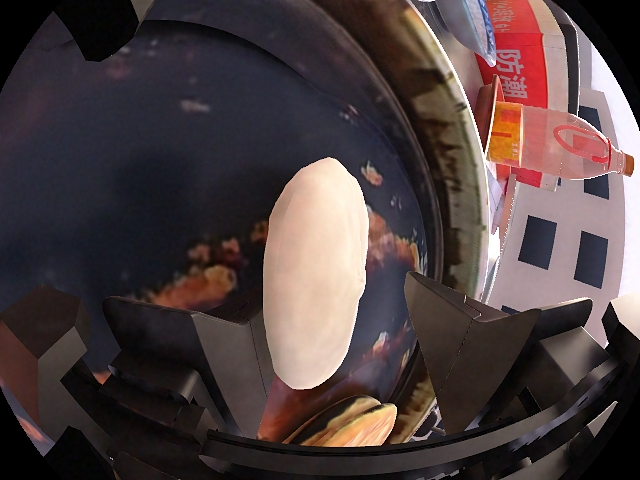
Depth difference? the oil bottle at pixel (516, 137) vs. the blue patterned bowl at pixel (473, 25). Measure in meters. 0.121
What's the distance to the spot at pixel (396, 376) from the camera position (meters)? 0.259
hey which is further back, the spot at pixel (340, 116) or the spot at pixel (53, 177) spot at pixel (340, 116)
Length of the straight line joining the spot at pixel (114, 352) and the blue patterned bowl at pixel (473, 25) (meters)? 0.372
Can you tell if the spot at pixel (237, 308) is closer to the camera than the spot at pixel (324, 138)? Yep
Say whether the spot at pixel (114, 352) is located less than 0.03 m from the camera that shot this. Nope
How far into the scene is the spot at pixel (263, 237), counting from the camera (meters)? 0.115
